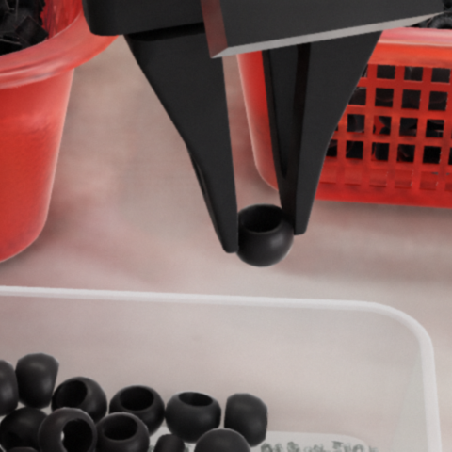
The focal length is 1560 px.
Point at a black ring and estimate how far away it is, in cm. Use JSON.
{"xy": [257, 232], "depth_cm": 42.9}
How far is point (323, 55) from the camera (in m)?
0.376
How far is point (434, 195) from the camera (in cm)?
59.6
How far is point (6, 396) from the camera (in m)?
0.470
